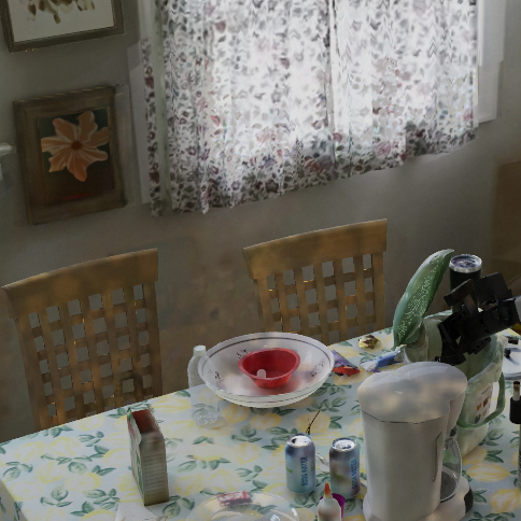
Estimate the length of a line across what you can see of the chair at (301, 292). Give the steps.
Real span ≈ 37.9 cm
Opposite edges: (256, 302), (384, 274)
Apparent span = √((384 − 256)² + (302 − 274)²) = 131 px
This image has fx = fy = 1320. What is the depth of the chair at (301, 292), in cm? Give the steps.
Distance = focal length × real span / apparent span = 1320 × 37.9 / 131 = 381.9 cm
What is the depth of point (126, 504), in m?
2.815
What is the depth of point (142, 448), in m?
2.749
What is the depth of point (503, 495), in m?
2.852
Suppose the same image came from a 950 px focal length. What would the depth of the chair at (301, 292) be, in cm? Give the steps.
Distance = focal length × real span / apparent span = 950 × 37.9 / 131 = 274.8 cm
